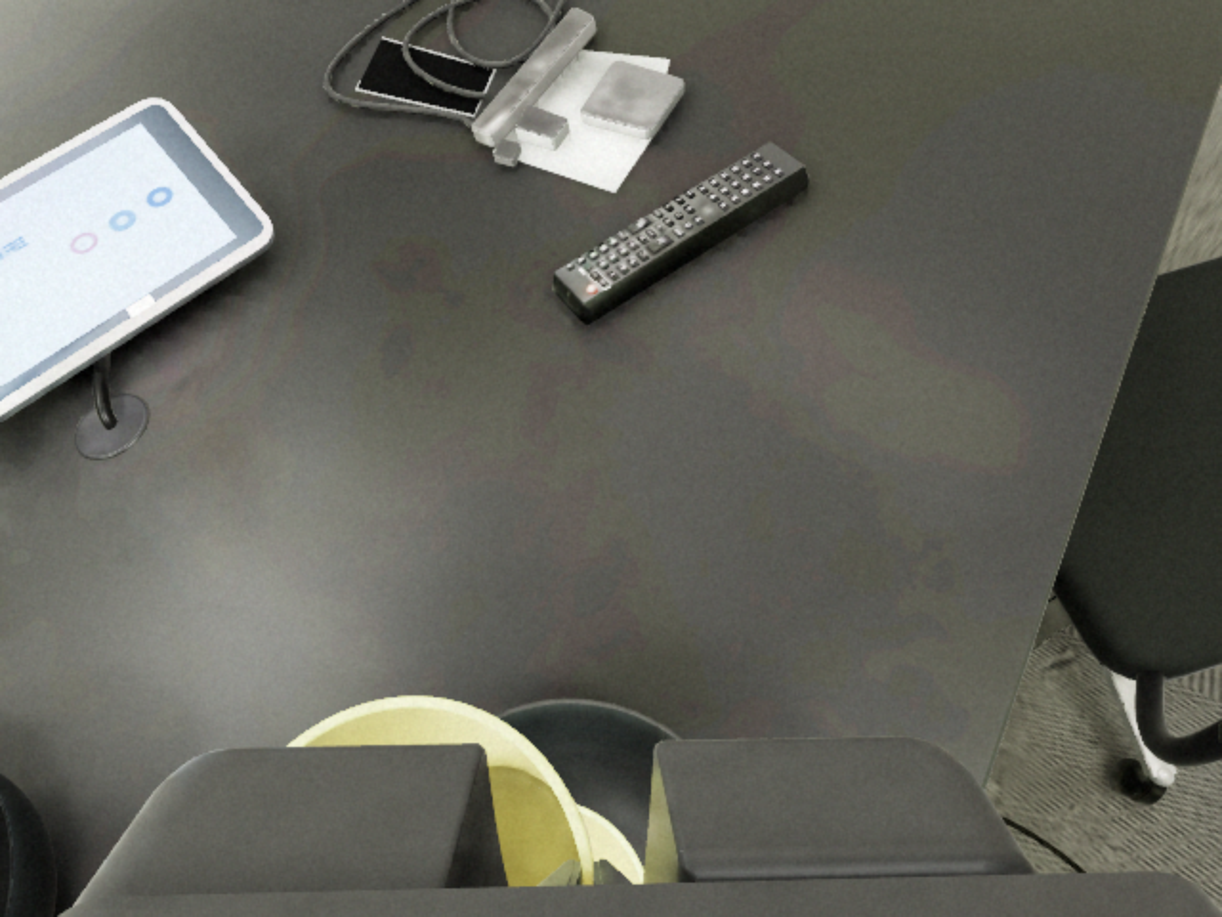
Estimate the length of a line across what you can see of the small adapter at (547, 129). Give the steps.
Actual size ≈ 4.2 cm
Opposite edges: (519, 121), (567, 136)
Apparent size = √((567 − 519)² + (136 − 121)²) = 50 px
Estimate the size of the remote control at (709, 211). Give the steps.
Actual size ≈ 21.0 cm
Opposite edges: (563, 303), (795, 158)
Apparent size = √((795 − 563)² + (303 − 158)²) = 274 px
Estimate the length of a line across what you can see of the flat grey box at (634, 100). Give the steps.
Actual size ≈ 7.1 cm
Opposite edges: (594, 89), (672, 112)
Apparent size = √((672 − 594)² + (112 − 89)²) = 81 px
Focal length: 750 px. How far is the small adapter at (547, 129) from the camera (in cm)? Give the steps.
Depth = focal length × actual size ÷ apparent size = 750 × 4.2 ÷ 50 = 63.0 cm
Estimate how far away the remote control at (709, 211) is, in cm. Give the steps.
Depth = focal length × actual size ÷ apparent size = 750 × 21.0 ÷ 274 = 57.5 cm
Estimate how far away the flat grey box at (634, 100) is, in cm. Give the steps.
Depth = focal length × actual size ÷ apparent size = 750 × 7.1 ÷ 81 = 65.7 cm
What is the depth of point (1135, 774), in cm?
94.3
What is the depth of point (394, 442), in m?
0.504
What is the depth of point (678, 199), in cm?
55.4
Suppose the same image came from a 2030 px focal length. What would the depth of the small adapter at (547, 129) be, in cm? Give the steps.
Depth = focal length × actual size ÷ apparent size = 2030 × 4.2 ÷ 50 = 170.5 cm
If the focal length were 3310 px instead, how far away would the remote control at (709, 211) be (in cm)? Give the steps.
Depth = focal length × actual size ÷ apparent size = 3310 × 21.0 ÷ 274 = 253.7 cm
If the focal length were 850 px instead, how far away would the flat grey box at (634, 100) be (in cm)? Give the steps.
Depth = focal length × actual size ÷ apparent size = 850 × 7.1 ÷ 81 = 74.5 cm
